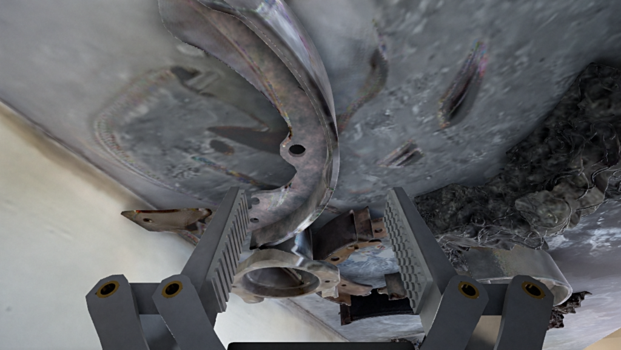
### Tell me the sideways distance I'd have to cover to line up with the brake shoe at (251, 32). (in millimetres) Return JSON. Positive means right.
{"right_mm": -29}

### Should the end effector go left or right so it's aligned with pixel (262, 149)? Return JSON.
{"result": "left"}

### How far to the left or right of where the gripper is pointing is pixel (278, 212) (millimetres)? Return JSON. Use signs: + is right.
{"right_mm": -29}

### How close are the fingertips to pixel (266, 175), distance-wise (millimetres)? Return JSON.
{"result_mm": 82}

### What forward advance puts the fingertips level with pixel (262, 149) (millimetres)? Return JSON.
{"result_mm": 58}

